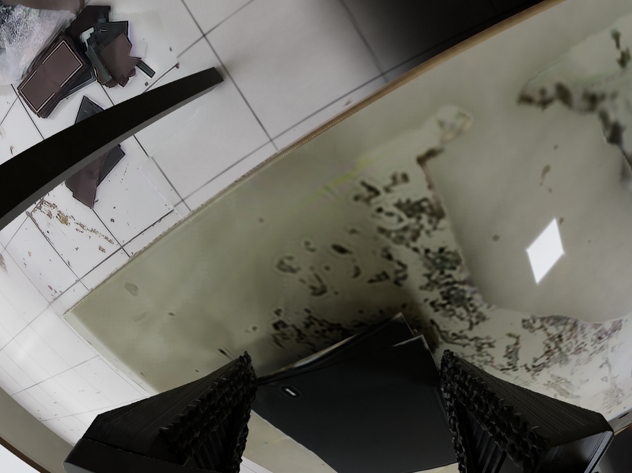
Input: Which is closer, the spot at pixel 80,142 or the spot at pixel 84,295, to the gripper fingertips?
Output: the spot at pixel 84,295
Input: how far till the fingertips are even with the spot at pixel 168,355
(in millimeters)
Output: 11 mm
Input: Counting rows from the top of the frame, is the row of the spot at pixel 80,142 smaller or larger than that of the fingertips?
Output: smaller
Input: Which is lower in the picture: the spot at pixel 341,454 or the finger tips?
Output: the spot at pixel 341,454
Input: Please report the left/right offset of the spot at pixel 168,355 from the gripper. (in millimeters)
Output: 85 mm left
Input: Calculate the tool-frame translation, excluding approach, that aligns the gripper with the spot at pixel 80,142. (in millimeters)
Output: 297 mm left / 88 mm up
